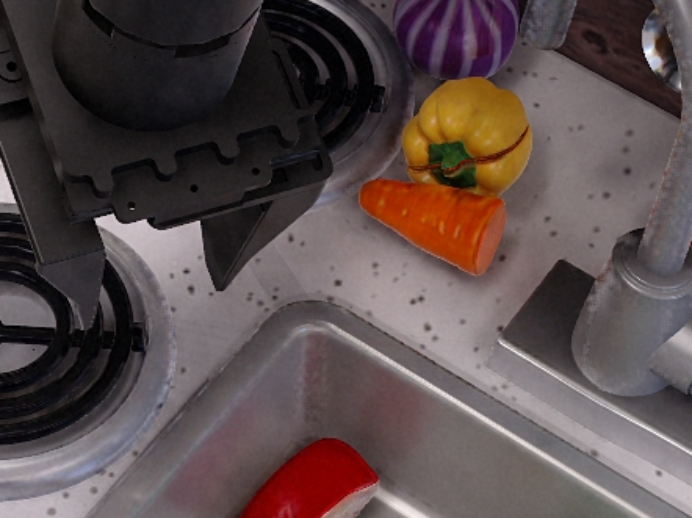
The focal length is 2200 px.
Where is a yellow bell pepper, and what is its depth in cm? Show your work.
Position in the image: (461, 122)
Endpoints: (401, 139), (521, 103)
Size in pixels = sqrt((521 - 401)^2 + (139 - 103)^2) = 125 px
Physical size ≈ 5.0 cm
Depth = focal length * physical size / size in pixels = 2200 * 5.0 / 125 = 88.0 cm
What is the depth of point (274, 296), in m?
0.867
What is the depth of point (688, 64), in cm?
71.8
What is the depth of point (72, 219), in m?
0.653
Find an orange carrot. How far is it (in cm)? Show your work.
Position in the image: (475, 238)
Endpoints: (372, 179), (499, 243)
Size in pixels = sqrt((499 - 372)^2 + (243 - 179)^2) = 142 px
Physical size ≈ 5.7 cm
Depth = focal length * physical size / size in pixels = 2200 * 5.7 / 142 = 88.3 cm
